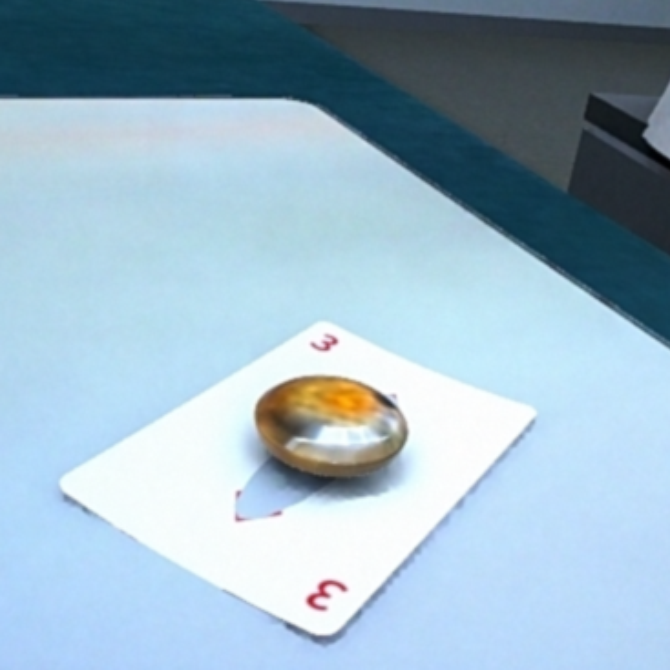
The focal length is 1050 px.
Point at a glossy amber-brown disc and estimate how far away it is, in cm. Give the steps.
Pixel: (342, 411)
Edges: (256, 425), (406, 425)
Span in the image = 406 − 256 = 150 px
Actual span ≈ 2.9 cm
Distance from the camera = focal length × actual span ÷ span in the image = 1050 × 2.9 ÷ 150 = 20.3 cm
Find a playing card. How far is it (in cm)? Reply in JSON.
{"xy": [156, 479], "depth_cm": 18.7}
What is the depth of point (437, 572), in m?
0.177
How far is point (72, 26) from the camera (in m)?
0.514
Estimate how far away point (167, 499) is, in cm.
18.3
